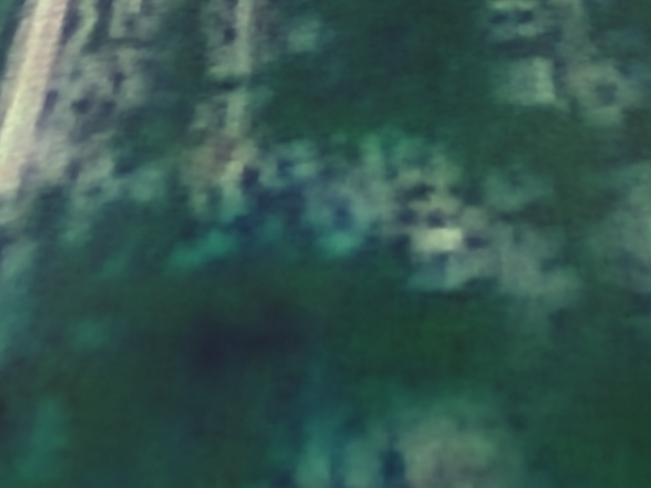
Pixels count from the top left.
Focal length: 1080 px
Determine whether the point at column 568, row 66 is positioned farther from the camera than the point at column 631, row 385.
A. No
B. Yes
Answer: B.
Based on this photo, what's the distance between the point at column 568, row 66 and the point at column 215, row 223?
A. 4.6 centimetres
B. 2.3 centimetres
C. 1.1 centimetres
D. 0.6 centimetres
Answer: A.
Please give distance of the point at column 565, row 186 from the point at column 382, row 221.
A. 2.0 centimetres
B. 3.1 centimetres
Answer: A.
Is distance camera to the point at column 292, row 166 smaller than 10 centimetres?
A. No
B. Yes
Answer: A.
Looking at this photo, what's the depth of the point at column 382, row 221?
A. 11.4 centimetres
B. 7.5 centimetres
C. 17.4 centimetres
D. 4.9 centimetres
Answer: A.
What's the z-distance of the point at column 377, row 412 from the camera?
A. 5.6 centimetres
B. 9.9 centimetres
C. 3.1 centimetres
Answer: B.
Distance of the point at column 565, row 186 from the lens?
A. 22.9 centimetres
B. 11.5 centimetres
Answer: B.
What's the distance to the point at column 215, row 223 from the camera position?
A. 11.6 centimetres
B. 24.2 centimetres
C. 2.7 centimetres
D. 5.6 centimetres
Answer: A.
